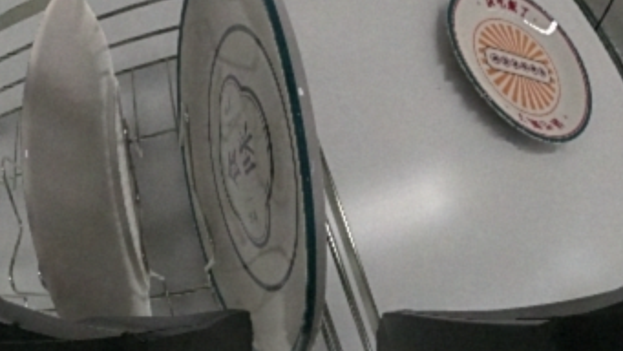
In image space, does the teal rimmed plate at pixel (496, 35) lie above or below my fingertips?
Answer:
Above.
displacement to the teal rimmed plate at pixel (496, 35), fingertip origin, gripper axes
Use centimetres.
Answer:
21.3 cm to the right / 9.3 cm up / 26.4 cm forward.
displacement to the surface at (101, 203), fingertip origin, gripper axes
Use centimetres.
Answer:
5.7 cm to the left / 2.7 cm up / 0.6 cm forward.
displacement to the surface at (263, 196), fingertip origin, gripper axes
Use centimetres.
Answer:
1.7 cm to the left / 1.1 cm up / 5.0 cm forward.
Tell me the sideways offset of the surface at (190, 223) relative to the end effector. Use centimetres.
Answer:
8.3 cm to the left.
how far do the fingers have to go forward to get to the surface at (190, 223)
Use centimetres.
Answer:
13.6 cm.
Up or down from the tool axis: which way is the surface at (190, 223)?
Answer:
Down.
